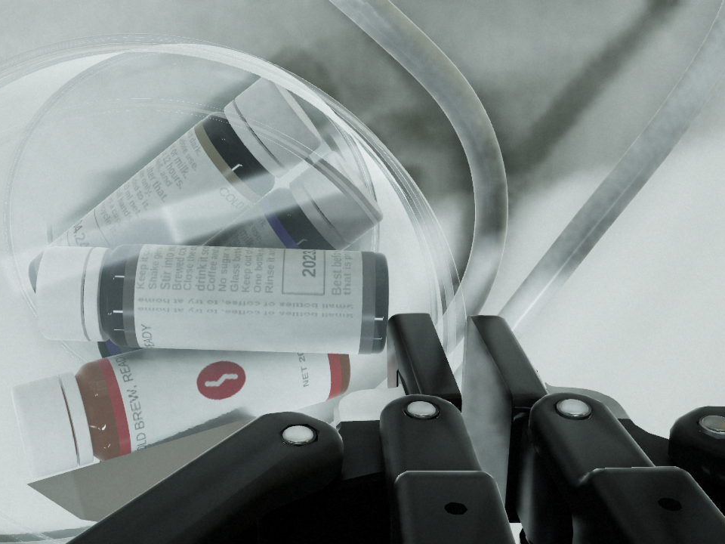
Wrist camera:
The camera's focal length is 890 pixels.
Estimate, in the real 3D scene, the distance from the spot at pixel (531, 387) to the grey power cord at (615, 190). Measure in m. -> About 0.078m.
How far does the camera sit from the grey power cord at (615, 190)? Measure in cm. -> Its depth is about 20.1cm.
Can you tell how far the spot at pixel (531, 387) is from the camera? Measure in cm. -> It's roughly 13.9cm from the lens.
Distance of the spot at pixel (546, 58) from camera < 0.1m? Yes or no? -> No
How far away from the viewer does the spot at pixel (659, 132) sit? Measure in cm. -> Close to 19.9cm.
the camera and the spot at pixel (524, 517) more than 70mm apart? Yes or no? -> Yes
